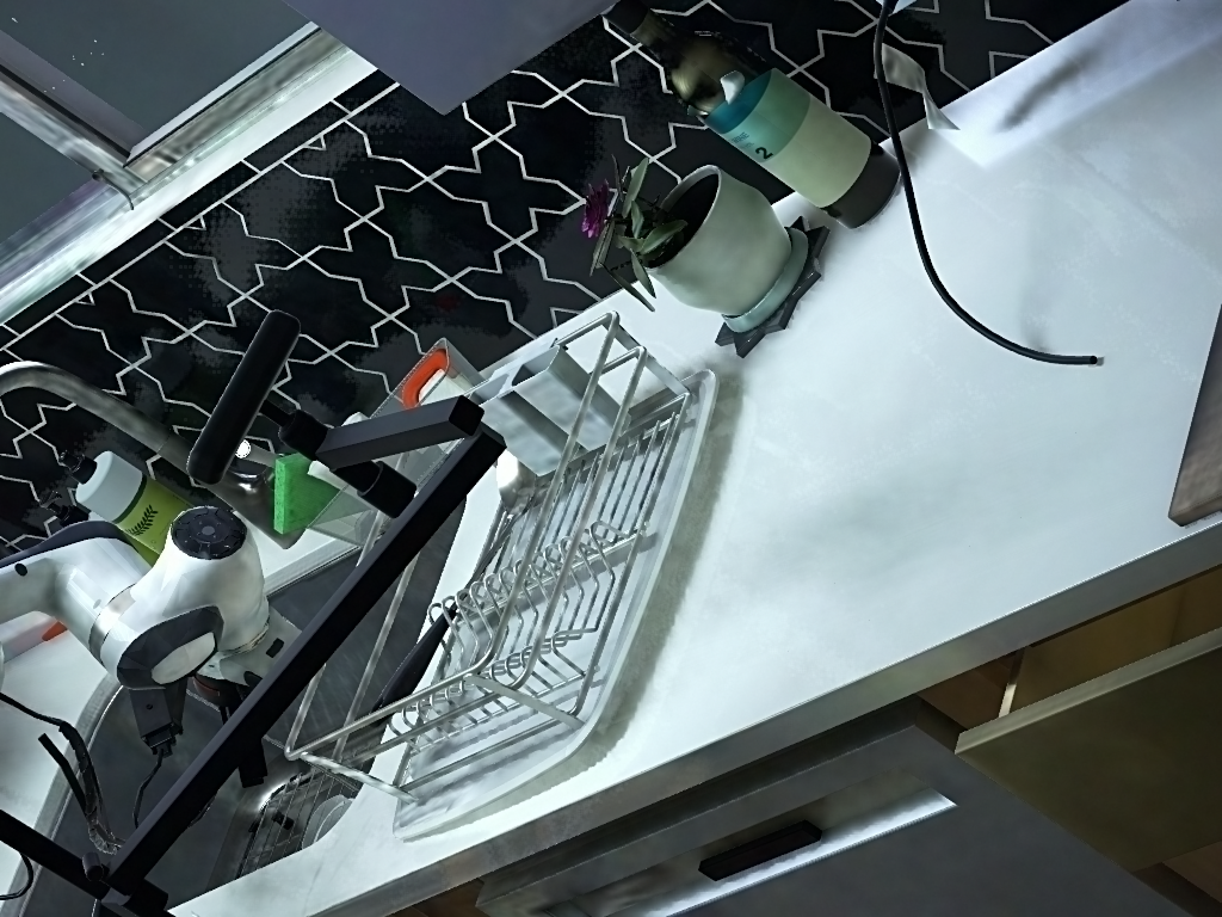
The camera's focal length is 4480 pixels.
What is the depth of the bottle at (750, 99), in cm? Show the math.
Real size ~ 7.3 cm
Edges: (723, 137), (774, 67)
Size in pixels = sqrt((774 - 723)**2 + (137 - 67)**2) = 87 px
Distance = focal length * real size / size in pixels = 4480 * 7.3 / 87 = 375.9 cm
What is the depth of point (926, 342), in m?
3.625
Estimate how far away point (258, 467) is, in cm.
462.8
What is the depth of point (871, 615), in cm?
344.2
